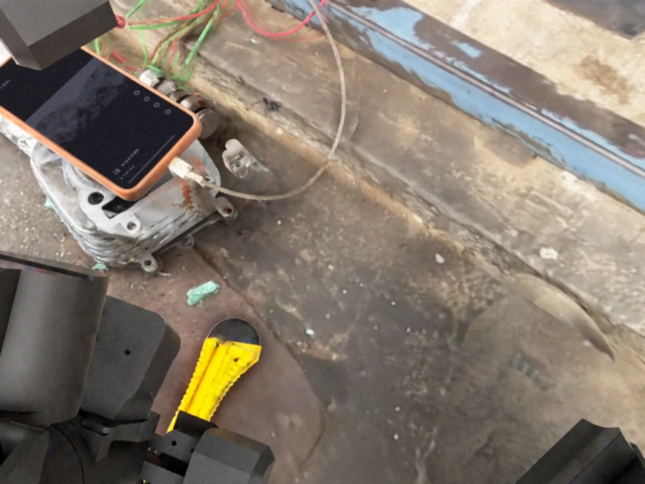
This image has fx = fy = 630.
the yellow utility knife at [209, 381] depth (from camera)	47 centimeters.
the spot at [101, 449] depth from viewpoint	30 centimeters.
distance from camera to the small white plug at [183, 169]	45 centimeters.
